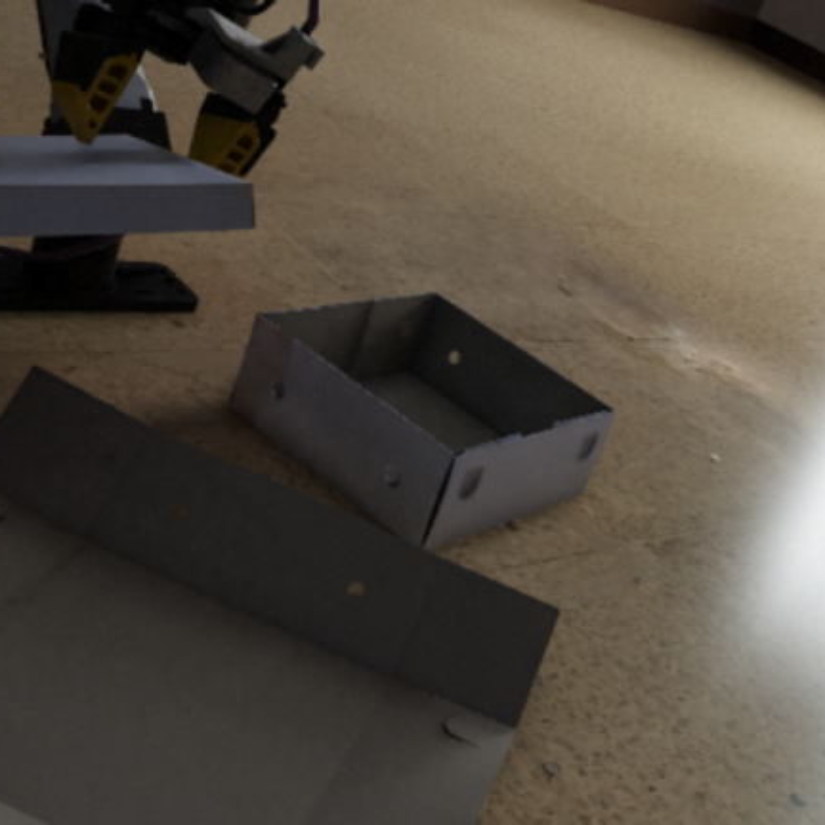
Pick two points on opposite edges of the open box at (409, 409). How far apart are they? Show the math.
True span ~ 25.6 cm
Opposite edges: (263, 313), (553, 503)
Apparent span = sqrt((553 - 263)**2 + (503 - 313)**2) = 347 px
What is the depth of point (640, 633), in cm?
93.2
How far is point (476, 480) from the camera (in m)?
0.934
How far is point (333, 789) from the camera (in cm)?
68.2
